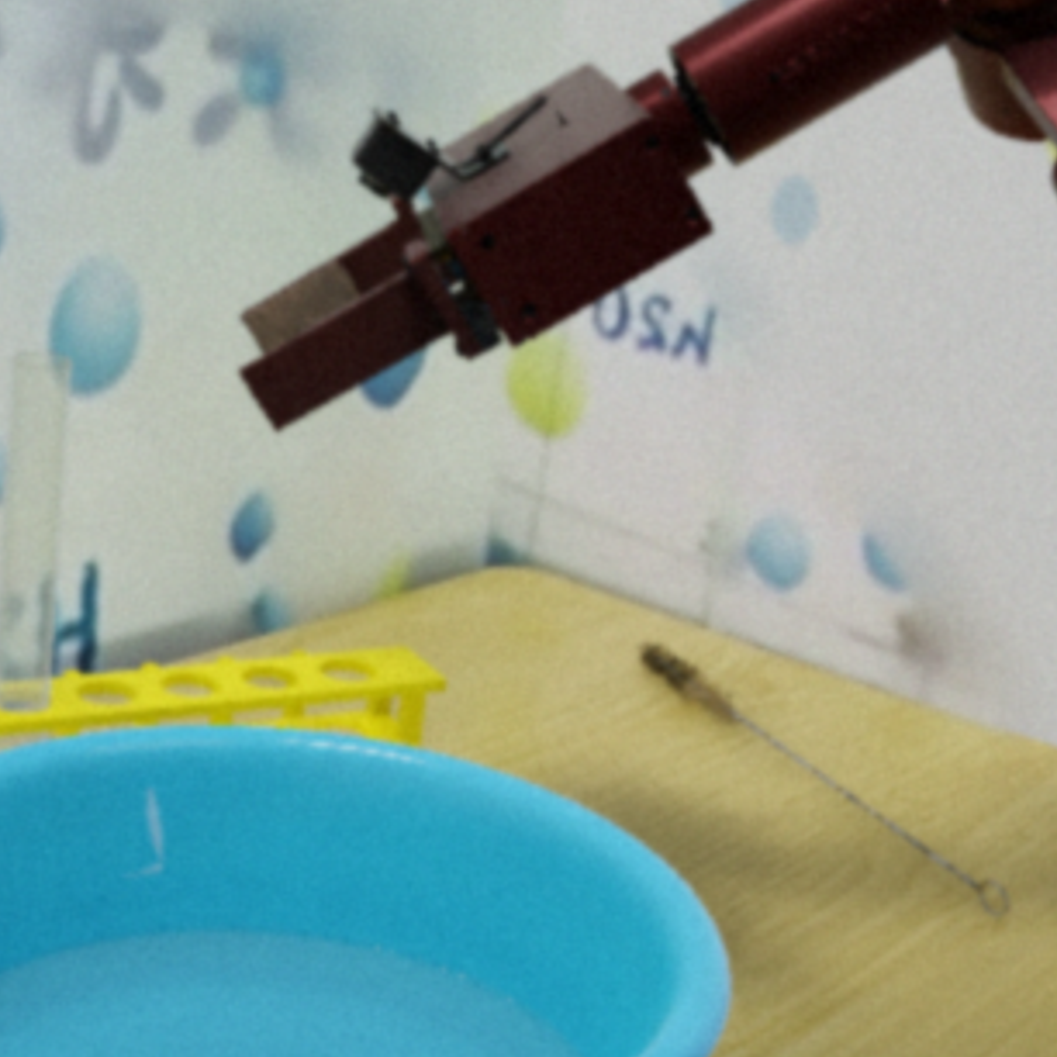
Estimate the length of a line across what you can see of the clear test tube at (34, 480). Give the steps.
Real size ~ 12.4 cm
Opposite edges: (20, 710), (42, 352)
Apparent size = sqrt((42 - 20)**2 + (710 - 352)**2) = 359 px
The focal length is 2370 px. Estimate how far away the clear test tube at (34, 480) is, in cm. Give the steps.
Distance = focal length * real size / apparent size = 2370 * 12.4 / 359 = 81.9 cm
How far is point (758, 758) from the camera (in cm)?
107.0
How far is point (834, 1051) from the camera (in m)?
0.824
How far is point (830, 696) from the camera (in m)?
1.156
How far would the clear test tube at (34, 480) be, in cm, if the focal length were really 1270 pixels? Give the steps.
Distance = focal length * real size / apparent size = 1270 * 12.4 / 359 = 43.9 cm
